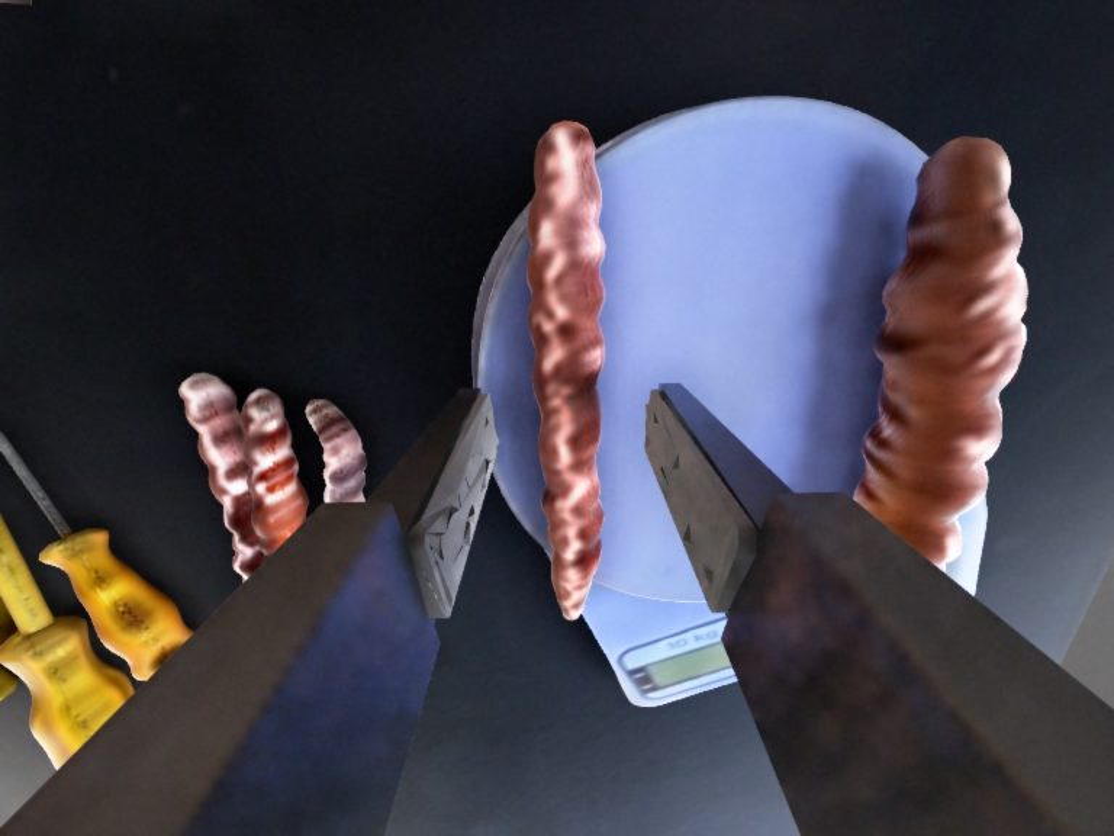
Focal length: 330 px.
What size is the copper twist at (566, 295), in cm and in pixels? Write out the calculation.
True size ~ 12.1 cm
Opposite edges: (566, 120), (566, 617)
Size in pixels = 617 - 120 = 497 px
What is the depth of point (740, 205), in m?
0.078
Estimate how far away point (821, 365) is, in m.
0.088
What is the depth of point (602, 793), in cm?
19.9
